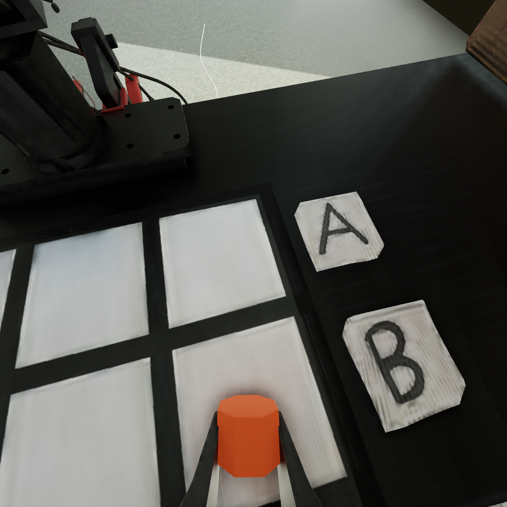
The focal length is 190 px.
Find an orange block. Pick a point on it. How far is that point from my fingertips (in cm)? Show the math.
Where the fingertips would meet: pixel (249, 418), depth ≈ 9.7 cm
Orange block: pixel (248, 458), depth ≈ 7.8 cm
Forward = object depth - fingertip depth = 7.8 - 9.7 = -1.9 cm
Right of the fingertips ≈ -0.1 cm
Down from the fingertips ≈ 0.0 cm
Total distance = sqrt(forward^2 + right^2 + down^2) = sqrt((-1.9)^2 + (-0.1)^2 + 0.0^2) = 1.9 cm
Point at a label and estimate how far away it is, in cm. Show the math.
Pixel: (319, 224)
Edges: (302, 238), (373, 223)
Span in pixels = sqrt((373 - 302)^2 + (238 - 223)^2) = 73 px
Actual span ≈ 6.0 cm
Depth = focal length * actual span / span in pixels = 190 * 6.0 / 73 = 15.6 cm
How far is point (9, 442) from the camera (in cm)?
10.9
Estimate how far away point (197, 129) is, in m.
0.197
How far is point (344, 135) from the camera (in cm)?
19.1
